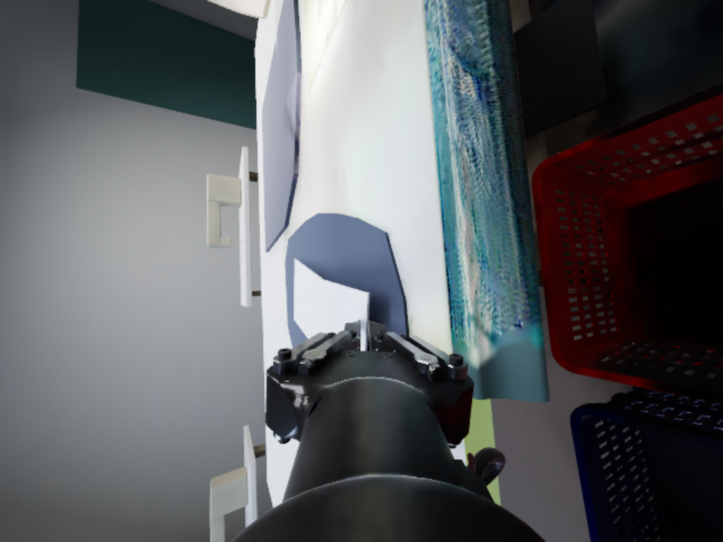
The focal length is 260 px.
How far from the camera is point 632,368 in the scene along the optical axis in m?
0.45

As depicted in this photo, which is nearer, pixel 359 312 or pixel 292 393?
pixel 292 393

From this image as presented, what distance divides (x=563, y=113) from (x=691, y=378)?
0.60 metres

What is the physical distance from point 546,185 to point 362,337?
562 millimetres

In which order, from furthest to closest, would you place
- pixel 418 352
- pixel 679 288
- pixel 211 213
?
pixel 211 213, pixel 679 288, pixel 418 352

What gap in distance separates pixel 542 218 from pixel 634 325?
0.36 metres

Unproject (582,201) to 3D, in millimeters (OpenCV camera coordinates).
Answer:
(518, -163, 600)

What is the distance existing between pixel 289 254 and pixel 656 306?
32.39 inches

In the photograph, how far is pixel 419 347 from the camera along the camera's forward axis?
136 millimetres

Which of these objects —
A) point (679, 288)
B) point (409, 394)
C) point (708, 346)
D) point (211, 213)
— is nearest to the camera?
point (409, 394)

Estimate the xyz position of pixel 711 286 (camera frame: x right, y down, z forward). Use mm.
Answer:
(693, 30, 507)

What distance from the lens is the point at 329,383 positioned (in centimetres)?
10.6

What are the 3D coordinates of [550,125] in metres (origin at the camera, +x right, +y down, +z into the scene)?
(0.475, -0.364, 0.643)

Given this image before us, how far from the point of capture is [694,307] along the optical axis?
52.6cm

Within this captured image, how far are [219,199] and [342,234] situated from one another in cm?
188.0

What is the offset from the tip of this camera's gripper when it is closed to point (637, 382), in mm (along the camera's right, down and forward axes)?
(442, 133, 181)

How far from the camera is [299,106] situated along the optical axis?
1.552 feet

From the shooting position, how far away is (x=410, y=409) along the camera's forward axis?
0.246ft

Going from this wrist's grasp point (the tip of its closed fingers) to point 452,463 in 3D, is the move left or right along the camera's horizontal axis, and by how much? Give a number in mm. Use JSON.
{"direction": "right", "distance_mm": 20}

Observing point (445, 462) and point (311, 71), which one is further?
point (311, 71)

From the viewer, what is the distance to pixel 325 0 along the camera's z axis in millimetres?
357

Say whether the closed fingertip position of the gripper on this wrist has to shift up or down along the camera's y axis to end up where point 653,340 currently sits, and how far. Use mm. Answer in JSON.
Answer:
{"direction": "down", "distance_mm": 109}

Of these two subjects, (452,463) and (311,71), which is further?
(311,71)

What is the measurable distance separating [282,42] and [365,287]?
2.038ft

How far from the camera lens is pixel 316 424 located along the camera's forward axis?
75mm

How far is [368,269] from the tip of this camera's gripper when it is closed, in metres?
0.05

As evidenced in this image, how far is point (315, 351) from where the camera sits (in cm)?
12.1
